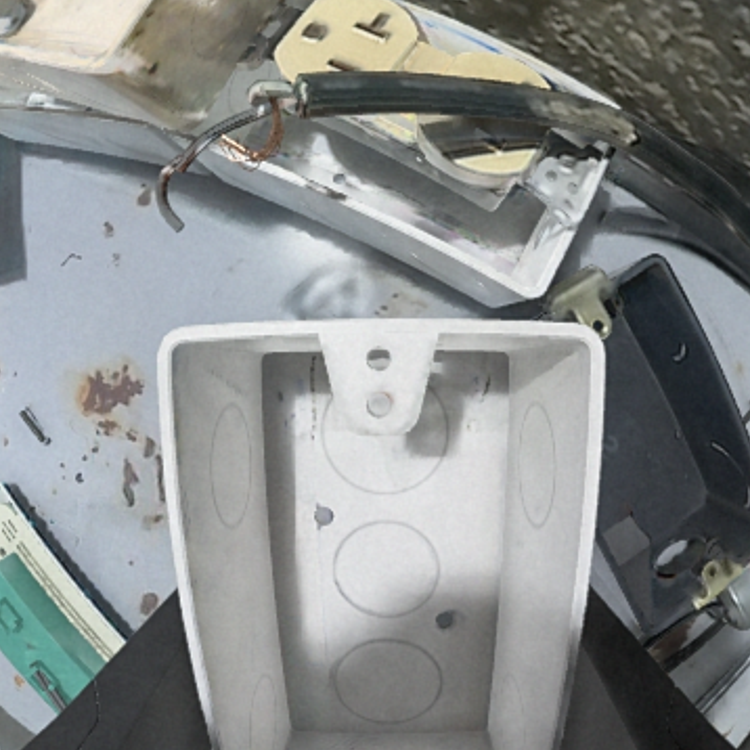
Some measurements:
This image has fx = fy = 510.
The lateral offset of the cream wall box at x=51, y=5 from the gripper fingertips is 0.104 metres to the left.
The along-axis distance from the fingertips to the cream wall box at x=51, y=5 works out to 0.091 metres.
